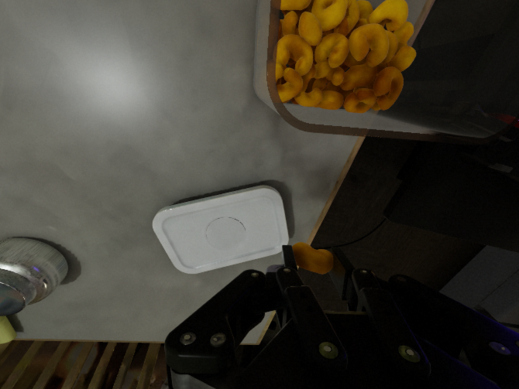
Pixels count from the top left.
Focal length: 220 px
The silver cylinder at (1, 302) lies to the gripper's left.
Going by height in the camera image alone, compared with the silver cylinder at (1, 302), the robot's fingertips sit higher.
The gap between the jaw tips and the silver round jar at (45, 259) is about 13 in.
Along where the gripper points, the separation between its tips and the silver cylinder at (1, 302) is 2 in.
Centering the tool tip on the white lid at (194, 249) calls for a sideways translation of 5 in to the left.
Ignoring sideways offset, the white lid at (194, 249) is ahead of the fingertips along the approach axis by 4 in.
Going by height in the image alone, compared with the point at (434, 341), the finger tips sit higher.
